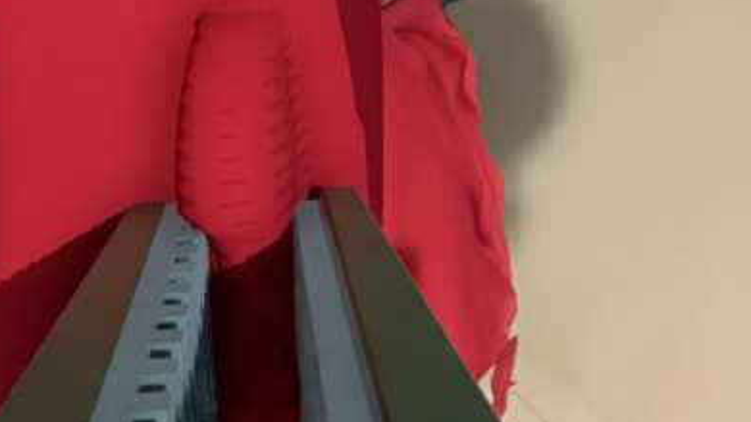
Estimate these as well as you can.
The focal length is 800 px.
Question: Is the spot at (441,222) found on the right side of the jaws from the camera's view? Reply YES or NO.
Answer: YES

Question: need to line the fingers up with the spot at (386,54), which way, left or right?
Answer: To bring the tool in line with the spot at (386,54), nudge it right.

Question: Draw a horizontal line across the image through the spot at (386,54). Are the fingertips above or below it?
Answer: The fingertips appear below the spot at (386,54) in the image.

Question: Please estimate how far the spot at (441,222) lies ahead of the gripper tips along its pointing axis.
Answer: Looking down the gripper's axis, the fingertips are behind the spot at (441,222) by 44 millimeters.

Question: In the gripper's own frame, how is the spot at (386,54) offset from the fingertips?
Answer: The fingertips will meet the spot at (386,54) after a gripper-frame move of 19 millimeters to the right, 20 millimeters up and 43 millimeters forward.

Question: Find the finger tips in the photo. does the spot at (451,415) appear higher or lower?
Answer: In the photo, the spot at (451,415) appears lower than the finger tips.

